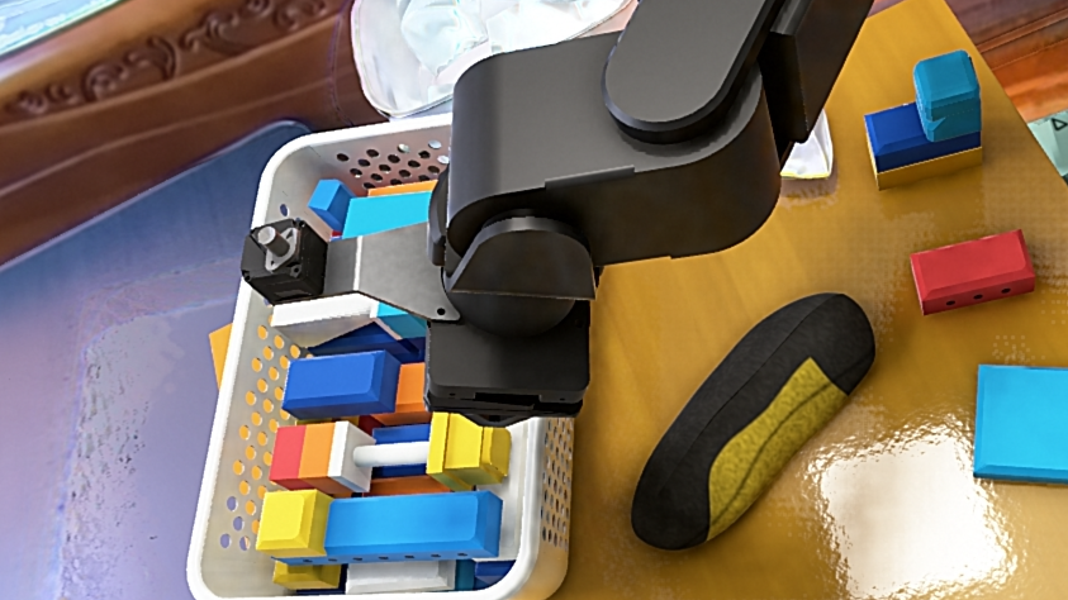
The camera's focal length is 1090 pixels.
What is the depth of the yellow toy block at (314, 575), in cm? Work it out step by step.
Real span ≈ 3.7 cm
Edges: (273, 574), (339, 577)
Span in the image = √((339 - 273)² + (577 - 574)²) = 66 px
Distance = focal length × real span / span in the image = 1090 × 3.7 / 66 = 61.1 cm
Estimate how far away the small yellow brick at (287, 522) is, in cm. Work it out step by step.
Real span ≈ 3.5 cm
Edges: (261, 518), (326, 528)
Span in the image = √((326 - 261)² + (528 - 518)²) = 66 px
Distance = focal length × real span / span in the image = 1090 × 3.5 / 66 = 57.8 cm
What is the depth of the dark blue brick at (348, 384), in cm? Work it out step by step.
Real span ≈ 6.7 cm
Edges: (285, 390), (398, 380)
Span in the image = √((398 - 285)² + (390 - 380)²) = 113 px
Distance = focal length × real span / span in the image = 1090 × 6.7 / 113 = 64.6 cm
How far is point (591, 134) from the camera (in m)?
0.349
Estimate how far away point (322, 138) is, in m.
0.699
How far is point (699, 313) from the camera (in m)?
0.701
